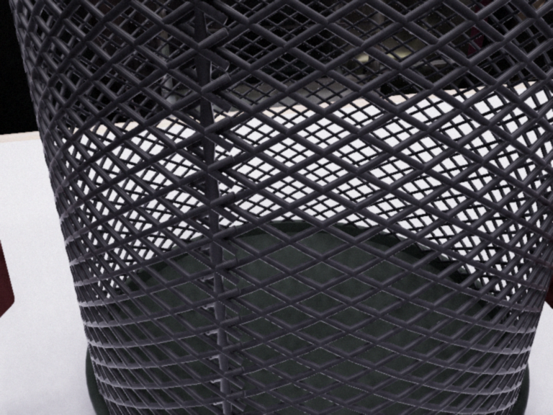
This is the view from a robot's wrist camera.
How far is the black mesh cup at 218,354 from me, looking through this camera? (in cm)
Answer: about 5.2cm
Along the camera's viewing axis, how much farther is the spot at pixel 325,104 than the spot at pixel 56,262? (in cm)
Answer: about 25.8cm
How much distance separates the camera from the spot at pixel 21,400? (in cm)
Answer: about 8.6cm
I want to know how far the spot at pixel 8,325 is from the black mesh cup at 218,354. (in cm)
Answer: about 7.5cm
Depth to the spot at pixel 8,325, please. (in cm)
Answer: about 10.5cm
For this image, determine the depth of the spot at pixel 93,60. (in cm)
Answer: about 8.7cm
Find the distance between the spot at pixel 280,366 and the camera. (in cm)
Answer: about 8.8cm
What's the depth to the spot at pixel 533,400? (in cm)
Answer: about 8.5cm
